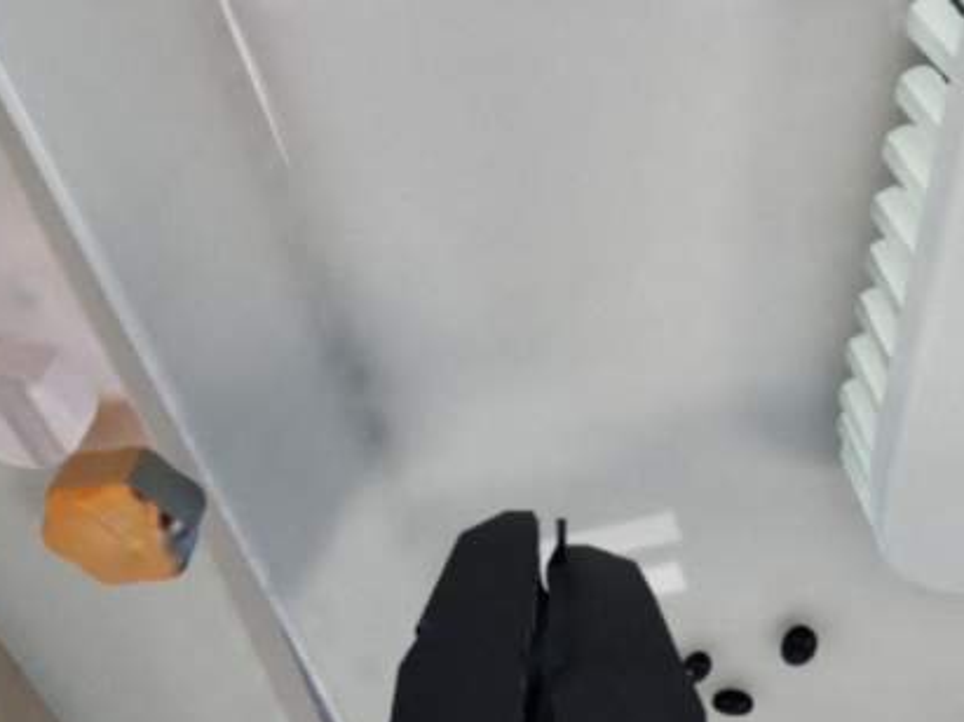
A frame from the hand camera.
forward distance from the gripper tips along the approach axis to pixel x=779, y=519 (inches): 1.4
pixel x=941, y=495 forward separation from the fingertips along the approach axis (inches): 0.4
L/R of pixel x=374, y=570 w.r.t. gripper: left
pixel x=941, y=495 lateral side relative to the gripper: right
pixel x=779, y=519 left or right of hand: right
